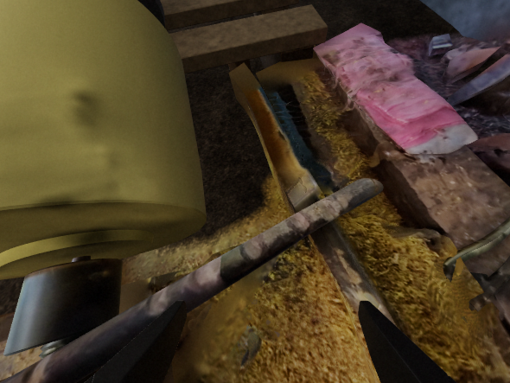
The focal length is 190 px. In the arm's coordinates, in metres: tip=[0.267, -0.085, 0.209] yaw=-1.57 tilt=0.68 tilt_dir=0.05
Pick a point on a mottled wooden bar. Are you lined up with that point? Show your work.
Mottled wooden bar: at (66, 367)
Going straight down, the gripper lands at: (281, 276)
Gap right in the picture ≈ -0.187 m
Gap up in the picture ≈ -0.063 m
Picture right, in the arm's axes = (cos(yaw), sin(yaw)) = (cos(-1.57), sin(-1.57)) = (0.001, -1.000)
Picture up, in the arm's axes = (-sin(yaw), cos(yaw)) = (1.000, 0.001)
Move = gap right × picture right + gap up × picture up = -0.187 × (0.001, -1.000) + (-0.063) × (1.000, 0.001) = (-0.063, 0.187) m
New position = tip + move = (0.267, -0.085) + (-0.063, 0.187) = (0.204, 0.102) m
Distance to move = √((-0.063)² + 0.187²) = 0.197 m
Lined up (within 0.02 m)? 0.197 ≥ 0.02, so no
